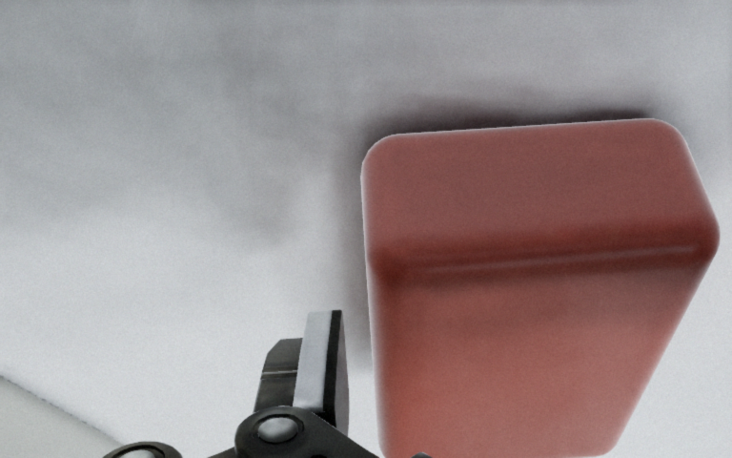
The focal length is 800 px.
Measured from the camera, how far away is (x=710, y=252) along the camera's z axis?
0.141m

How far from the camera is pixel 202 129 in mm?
158

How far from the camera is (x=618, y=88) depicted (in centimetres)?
15.5

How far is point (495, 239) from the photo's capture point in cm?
13.9

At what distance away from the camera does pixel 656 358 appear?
169 mm

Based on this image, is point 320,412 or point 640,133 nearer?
point 320,412

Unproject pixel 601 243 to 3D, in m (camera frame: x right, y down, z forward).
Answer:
(0.041, 0.003, 0.139)

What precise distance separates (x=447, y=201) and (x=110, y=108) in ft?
0.218

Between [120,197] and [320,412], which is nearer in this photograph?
[320,412]

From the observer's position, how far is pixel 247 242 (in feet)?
0.616

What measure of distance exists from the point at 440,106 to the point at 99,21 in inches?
2.54

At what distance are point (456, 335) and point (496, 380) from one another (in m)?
0.022

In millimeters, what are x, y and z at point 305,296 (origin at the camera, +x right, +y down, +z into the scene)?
(-16, 17, 207)

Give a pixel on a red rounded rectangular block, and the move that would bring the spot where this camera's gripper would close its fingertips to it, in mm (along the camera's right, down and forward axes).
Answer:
(509,232), offset (-13, -18, -28)

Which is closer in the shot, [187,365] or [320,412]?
[320,412]

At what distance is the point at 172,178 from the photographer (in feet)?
0.554

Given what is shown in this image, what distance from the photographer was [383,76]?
15.0cm
